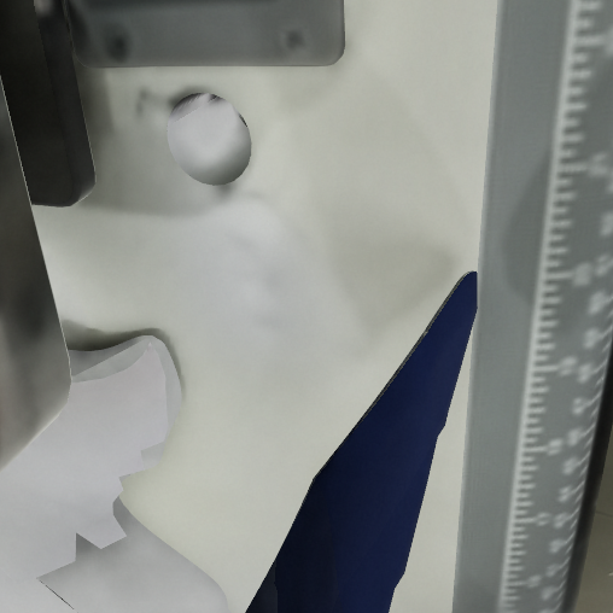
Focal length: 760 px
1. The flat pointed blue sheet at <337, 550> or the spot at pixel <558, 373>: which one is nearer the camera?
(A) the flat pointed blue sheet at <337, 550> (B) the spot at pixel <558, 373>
(A) the flat pointed blue sheet at <337, 550>
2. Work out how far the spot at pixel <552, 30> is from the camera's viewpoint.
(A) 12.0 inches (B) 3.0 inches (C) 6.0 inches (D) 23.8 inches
(C) 6.0 inches
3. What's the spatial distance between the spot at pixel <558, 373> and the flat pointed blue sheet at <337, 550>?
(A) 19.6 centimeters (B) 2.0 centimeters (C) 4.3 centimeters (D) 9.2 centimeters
(D) 9.2 centimeters
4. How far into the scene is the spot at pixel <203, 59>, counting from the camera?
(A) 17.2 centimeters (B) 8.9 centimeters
(A) 17.2 centimeters
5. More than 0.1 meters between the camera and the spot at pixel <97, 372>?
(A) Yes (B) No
(A) Yes
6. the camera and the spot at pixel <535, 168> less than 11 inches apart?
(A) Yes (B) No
(A) Yes
